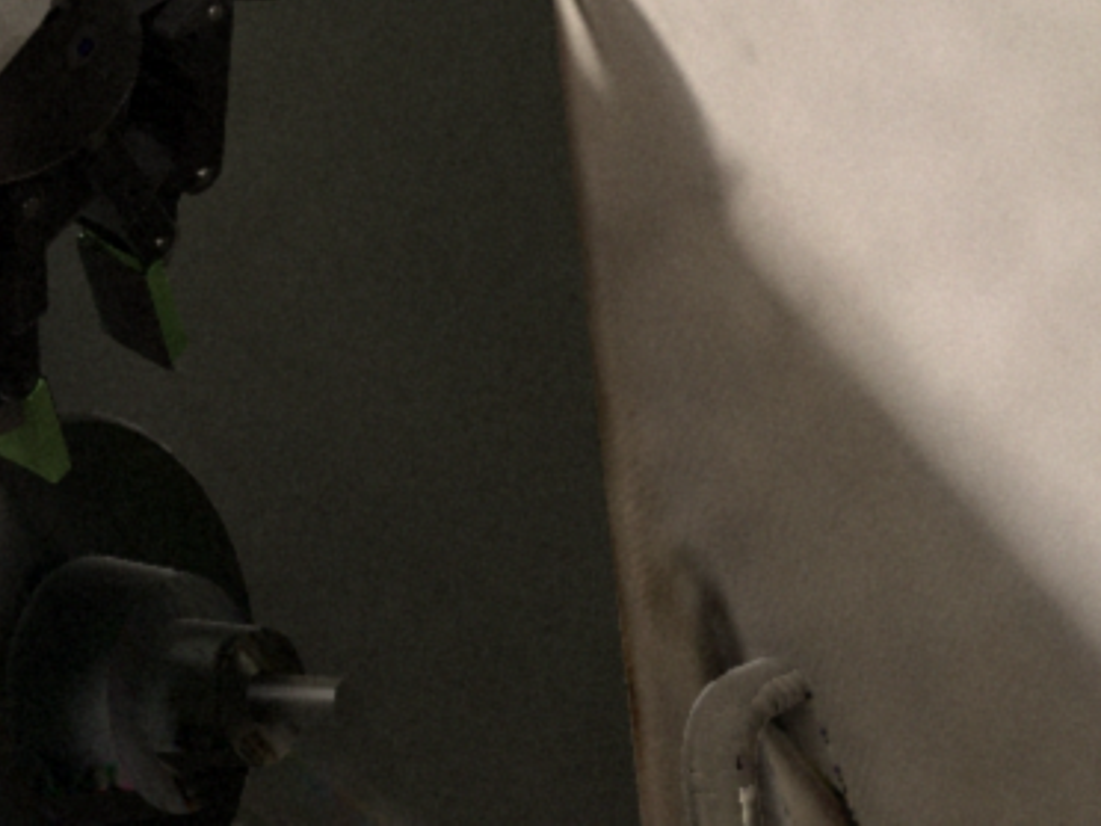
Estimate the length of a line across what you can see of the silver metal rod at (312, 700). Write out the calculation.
Physical size ≈ 3.5 cm
Opposite edges: (245, 700), (363, 700)
Size in the image = 363 − 245 = 118 px
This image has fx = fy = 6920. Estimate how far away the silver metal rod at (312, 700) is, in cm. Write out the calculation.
Depth = focal length × physical size ÷ size in the image = 6920 × 3.5 ÷ 118 = 205.3 cm
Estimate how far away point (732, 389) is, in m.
1.42
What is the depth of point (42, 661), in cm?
201.2
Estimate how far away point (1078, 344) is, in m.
1.36
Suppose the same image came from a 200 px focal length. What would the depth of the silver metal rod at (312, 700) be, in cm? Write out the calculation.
Depth = focal length × physical size ÷ size in the image = 200 × 3.5 ÷ 118 = 5.9 cm
